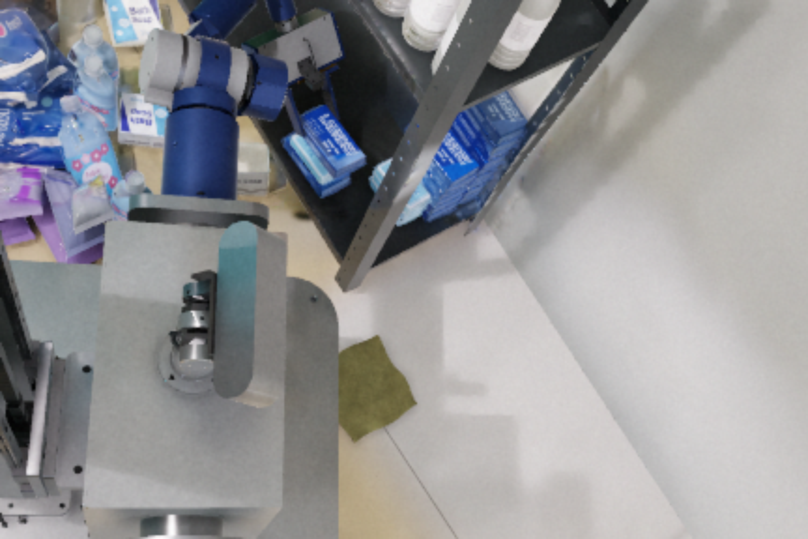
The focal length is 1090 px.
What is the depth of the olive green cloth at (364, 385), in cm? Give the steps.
Actual span ≈ 15.7 cm
Opposite edges: (345, 348), (386, 426)
Span in pixels = √((386 − 345)² + (426 − 348)²) = 88 px
Distance from the camera = focal length × actual span ÷ span in pixels = 1090 × 15.7 ÷ 88 = 194.5 cm
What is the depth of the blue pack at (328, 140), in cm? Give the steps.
Actual span ≈ 13.2 cm
Opposite edges: (306, 110), (352, 172)
Span in pixels = √((352 − 306)² + (172 − 110)²) = 77 px
Distance from the camera = focal length × actual span ÷ span in pixels = 1090 × 13.2 ÷ 77 = 186.9 cm
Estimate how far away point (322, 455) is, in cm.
150.5
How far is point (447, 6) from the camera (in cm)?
130.2
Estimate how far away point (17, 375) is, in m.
1.25
